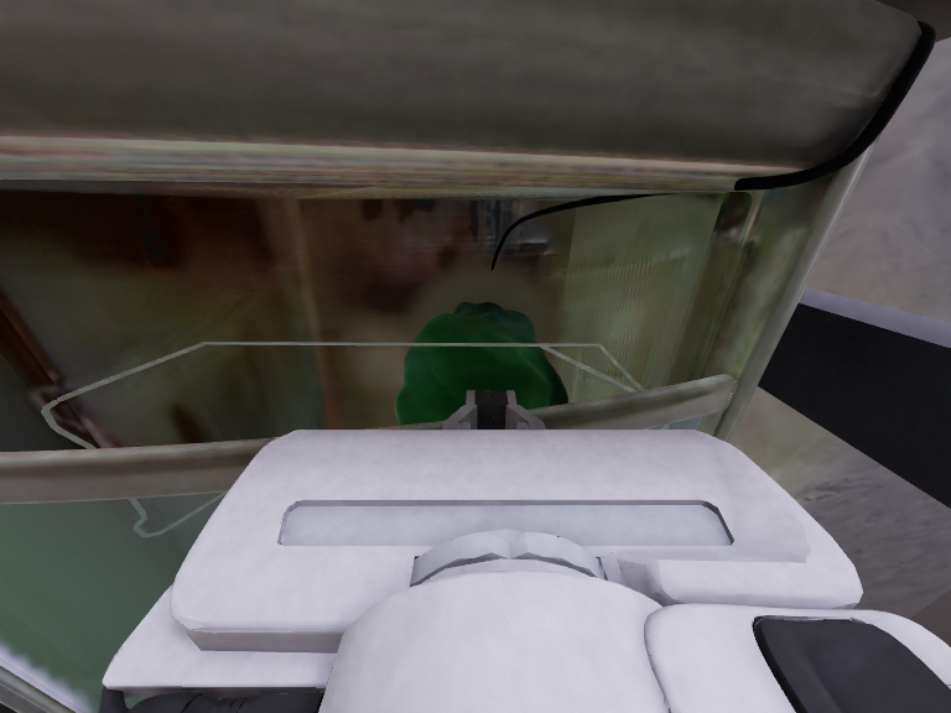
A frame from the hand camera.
gripper-frame offset to the surface at (785, 12)?
A: right by 12 cm / down by 18 cm / forward by 2 cm B: left by 12 cm / up by 18 cm / forward by 2 cm C: left by 12 cm / down by 18 cm / forward by 2 cm D: right by 12 cm / up by 18 cm / forward by 2 cm

D

Need depth of the surface at (811, 53) from the camera.
A: 14 cm B: 25 cm C: 7 cm D: 4 cm

A

lateral delta fingertips to the surface at (811, 53)
A: right by 14 cm B: left by 14 cm

A

How far apart are the jaw tips and the surface at (743, 311)?
A: 20 cm B: 40 cm

A

